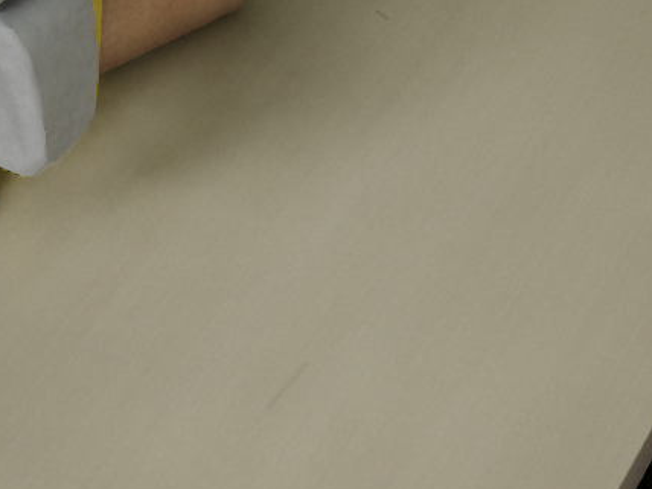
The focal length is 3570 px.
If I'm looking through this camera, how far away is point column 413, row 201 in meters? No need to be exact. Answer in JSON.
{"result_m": 1.4}
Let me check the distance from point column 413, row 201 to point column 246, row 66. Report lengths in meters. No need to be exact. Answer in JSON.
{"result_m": 0.1}
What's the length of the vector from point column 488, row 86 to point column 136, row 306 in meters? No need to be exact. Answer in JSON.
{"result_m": 0.2}
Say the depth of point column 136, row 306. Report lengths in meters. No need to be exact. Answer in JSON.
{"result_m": 1.4}
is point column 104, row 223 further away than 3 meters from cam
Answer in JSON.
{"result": false}
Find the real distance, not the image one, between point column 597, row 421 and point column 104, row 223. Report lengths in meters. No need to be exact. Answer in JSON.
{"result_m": 0.2}
